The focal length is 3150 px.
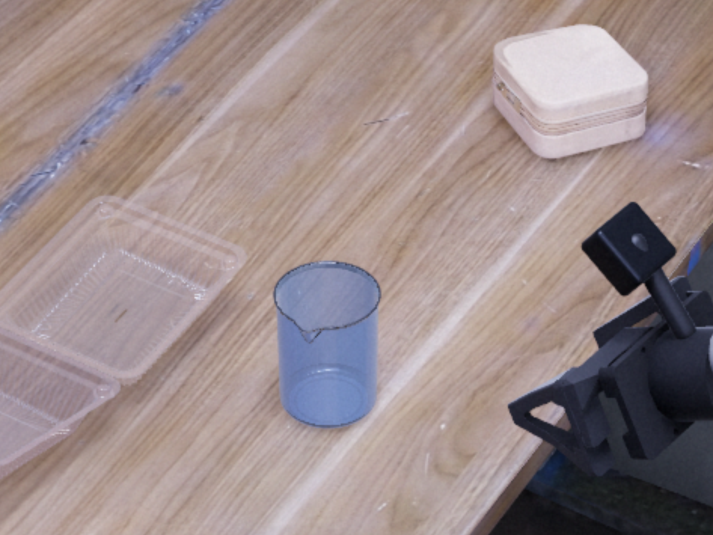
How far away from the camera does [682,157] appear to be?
2413 millimetres

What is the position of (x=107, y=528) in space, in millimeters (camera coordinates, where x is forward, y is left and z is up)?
(2089, 165, -173)

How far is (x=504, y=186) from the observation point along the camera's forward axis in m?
2.386

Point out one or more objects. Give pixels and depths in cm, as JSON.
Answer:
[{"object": "clear clamshell container", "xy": [143, 261], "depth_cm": 229.2}, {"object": "pale jewelry box", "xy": [602, 97], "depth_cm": 239.2}, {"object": "transparent measuring cup", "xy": [330, 368], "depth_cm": 212.7}]

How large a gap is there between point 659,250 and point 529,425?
145 millimetres

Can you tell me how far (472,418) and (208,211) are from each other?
0.304 metres

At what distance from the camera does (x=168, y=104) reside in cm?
247.2

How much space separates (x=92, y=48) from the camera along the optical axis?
2534 millimetres

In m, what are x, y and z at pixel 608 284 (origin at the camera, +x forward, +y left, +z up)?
(2.291, -0.182, -0.012)

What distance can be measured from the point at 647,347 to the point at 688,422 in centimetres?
5.9

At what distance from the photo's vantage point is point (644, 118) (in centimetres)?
242.6

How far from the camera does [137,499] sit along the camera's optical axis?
2111mm

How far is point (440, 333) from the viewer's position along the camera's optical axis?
224.8 centimetres

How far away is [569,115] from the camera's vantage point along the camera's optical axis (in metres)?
2.388
